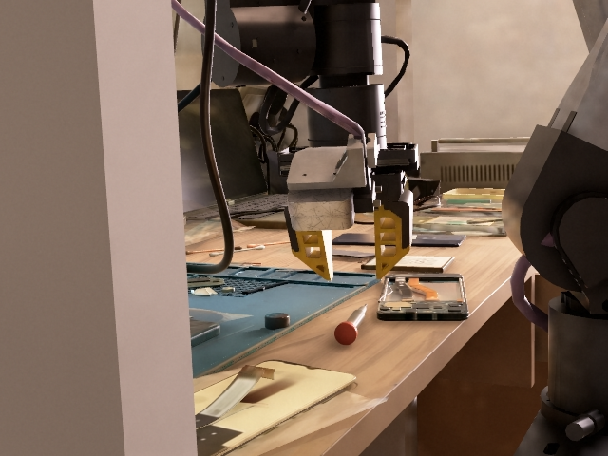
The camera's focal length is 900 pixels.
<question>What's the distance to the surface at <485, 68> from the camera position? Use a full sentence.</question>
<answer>The depth of the surface at <485, 68> is 60.7 inches.</answer>
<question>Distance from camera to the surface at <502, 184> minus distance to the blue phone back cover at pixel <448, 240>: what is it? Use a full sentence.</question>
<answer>The distance from the camera to the surface at <502, 184> exceeds that to the blue phone back cover at pixel <448, 240> by 14.3 inches.</answer>
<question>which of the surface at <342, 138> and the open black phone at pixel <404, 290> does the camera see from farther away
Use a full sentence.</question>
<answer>Given the surface at <342, 138> and the open black phone at pixel <404, 290>, the farther one from the lens is the open black phone at pixel <404, 290>.</answer>
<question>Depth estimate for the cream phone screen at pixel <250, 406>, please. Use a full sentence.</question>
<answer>Along the camera's viewing axis, the cream phone screen at pixel <250, 406> is 20.1 inches out.</answer>
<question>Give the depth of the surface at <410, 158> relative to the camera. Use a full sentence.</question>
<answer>The surface at <410, 158> has a depth from the camera of 24.5 inches.</answer>
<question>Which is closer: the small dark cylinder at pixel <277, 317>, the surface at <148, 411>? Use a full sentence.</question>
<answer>The small dark cylinder at pixel <277, 317> and the surface at <148, 411> differ in depth, and the closer of them is the surface at <148, 411>.</answer>
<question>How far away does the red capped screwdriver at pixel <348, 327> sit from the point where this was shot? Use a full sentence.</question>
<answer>In this image, the depth of the red capped screwdriver at pixel <348, 327> is roughly 25.2 inches.</answer>
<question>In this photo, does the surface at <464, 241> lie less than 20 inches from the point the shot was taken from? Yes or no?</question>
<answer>no</answer>
